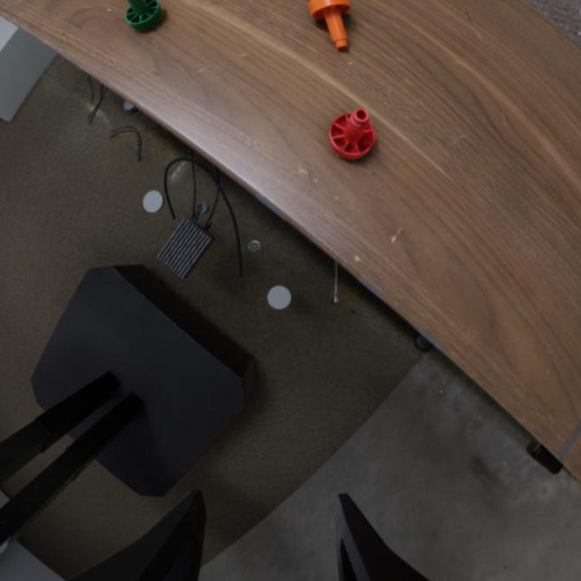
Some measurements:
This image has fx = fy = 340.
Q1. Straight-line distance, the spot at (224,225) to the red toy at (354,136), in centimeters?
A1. about 93.4cm

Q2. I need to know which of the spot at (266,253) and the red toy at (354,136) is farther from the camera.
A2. the spot at (266,253)

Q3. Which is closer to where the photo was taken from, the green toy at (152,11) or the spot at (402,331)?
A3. the green toy at (152,11)

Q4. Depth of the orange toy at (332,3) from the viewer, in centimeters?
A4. about 19.8cm

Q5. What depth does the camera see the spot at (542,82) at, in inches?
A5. about 9.0in

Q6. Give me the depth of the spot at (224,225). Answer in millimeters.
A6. about 1105mm

